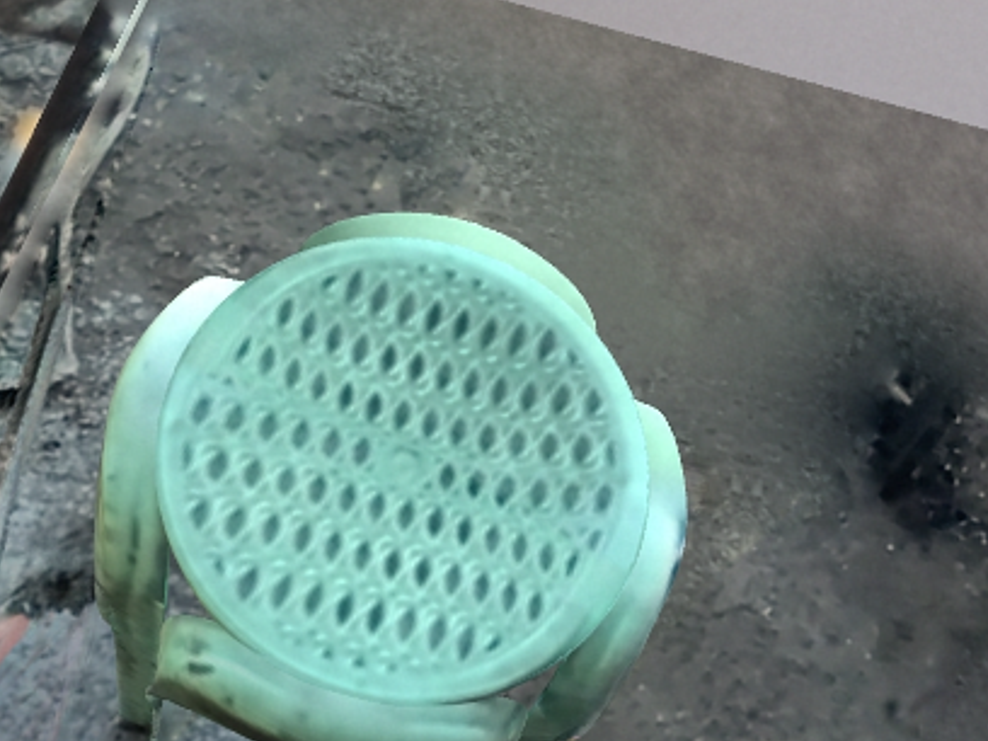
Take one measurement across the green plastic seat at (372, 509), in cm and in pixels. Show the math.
Real size ≈ 31.7 cm
Edges: (102, 443), (672, 584)
Size in the image = √((672 − 102)² + (584 − 443)²) = 587 px
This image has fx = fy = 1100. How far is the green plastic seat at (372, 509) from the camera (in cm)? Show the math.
Distance from the camera = focal length × real size / size in the image = 1100 × 31.7 / 587 = 59.4 cm
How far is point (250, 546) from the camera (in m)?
0.56
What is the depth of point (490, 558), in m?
0.59
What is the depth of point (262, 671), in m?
0.55
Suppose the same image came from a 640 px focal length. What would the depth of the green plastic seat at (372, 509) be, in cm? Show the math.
Distance from the camera = focal length × real size / size in the image = 640 × 31.7 / 587 = 34.6 cm
